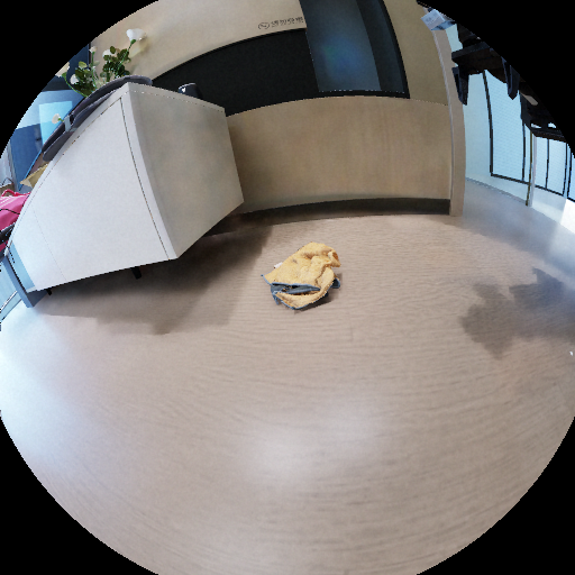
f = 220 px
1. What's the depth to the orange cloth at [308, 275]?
0.331 meters.
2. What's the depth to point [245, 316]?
0.337 meters.
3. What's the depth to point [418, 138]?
0.461 meters.
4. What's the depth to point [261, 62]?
0.379 meters.
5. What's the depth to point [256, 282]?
0.414 meters.
